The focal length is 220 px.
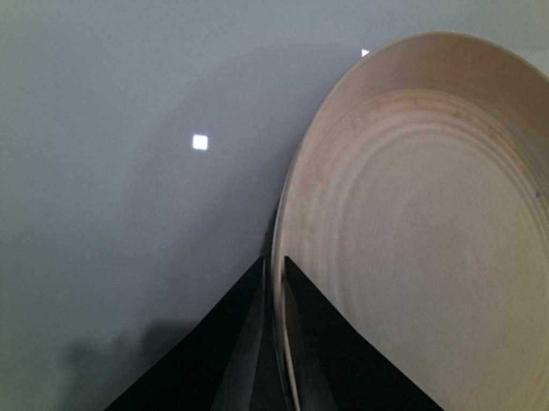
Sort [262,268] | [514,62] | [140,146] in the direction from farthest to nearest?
[514,62] → [140,146] → [262,268]

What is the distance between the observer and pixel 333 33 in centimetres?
13.8

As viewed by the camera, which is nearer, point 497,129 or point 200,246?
point 200,246

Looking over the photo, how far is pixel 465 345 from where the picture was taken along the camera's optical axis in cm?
11.1

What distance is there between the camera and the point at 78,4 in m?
0.097

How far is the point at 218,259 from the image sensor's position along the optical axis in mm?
96

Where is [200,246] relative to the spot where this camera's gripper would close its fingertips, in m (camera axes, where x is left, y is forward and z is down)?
(0.031, 0.013, -0.007)

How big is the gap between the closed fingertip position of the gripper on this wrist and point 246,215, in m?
0.032

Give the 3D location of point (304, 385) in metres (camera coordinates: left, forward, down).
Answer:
(-0.007, 0.049, 0.040)

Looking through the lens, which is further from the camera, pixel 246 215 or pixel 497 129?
pixel 497 129

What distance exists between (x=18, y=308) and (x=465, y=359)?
187 mm

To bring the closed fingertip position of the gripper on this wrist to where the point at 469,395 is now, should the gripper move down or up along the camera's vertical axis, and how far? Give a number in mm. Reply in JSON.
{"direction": "down", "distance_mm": 67}

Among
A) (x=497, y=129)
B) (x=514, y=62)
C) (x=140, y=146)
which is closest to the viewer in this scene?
(x=140, y=146)

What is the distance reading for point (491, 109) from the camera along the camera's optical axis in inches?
5.58

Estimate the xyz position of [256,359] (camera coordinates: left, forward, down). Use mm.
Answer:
(5, 62, 43)

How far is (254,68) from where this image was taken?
0.118m

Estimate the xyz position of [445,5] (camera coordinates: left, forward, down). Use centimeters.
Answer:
(-13.7, 18.0, -16.1)

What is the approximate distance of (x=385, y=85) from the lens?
115 mm

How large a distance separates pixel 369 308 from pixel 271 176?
7.5cm

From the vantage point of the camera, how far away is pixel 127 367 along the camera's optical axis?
3.19 inches

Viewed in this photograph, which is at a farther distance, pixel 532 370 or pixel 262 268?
pixel 532 370

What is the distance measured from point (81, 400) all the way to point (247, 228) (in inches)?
3.21

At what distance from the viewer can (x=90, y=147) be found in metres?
0.089

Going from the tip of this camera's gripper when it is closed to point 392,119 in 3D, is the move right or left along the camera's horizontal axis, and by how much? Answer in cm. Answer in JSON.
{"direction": "right", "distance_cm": 6.4}

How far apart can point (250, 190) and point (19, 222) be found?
8.4cm

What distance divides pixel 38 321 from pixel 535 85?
259mm

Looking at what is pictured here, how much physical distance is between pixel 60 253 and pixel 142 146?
49 millimetres
